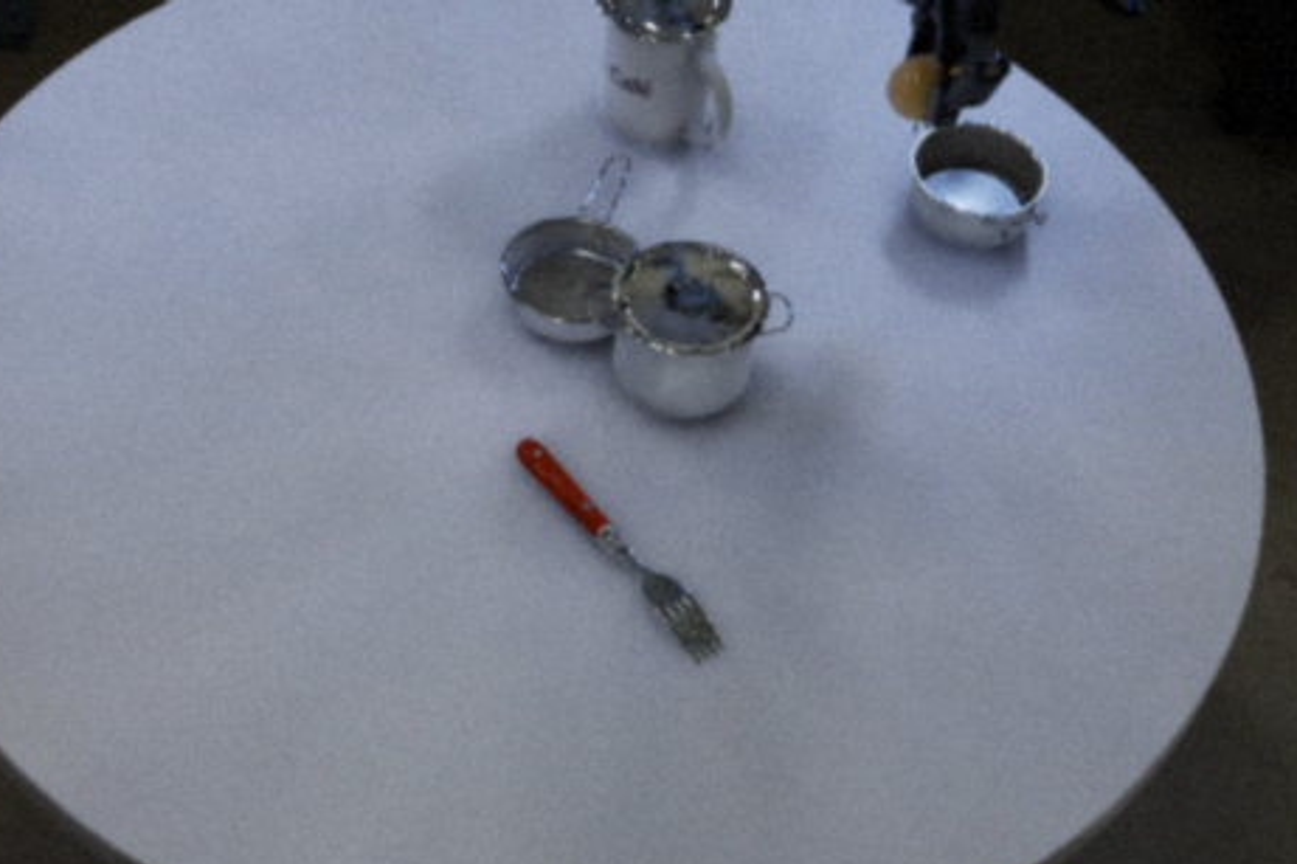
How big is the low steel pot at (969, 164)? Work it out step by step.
Real size ≈ 9.6 cm
Edge pixels: (912, 184), (1046, 184)
Size in pixels = 1046 - 912 = 134 px
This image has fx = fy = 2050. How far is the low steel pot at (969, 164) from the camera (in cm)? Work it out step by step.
Distance = focal length · real size / size in pixels = 2050 · 9.6 / 134 = 146.9 cm
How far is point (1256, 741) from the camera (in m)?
2.13
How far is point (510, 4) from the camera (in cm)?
156.4
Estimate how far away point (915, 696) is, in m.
1.23
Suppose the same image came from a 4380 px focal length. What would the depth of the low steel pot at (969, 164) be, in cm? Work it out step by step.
Distance = focal length · real size / size in pixels = 4380 · 9.6 / 134 = 313.8 cm
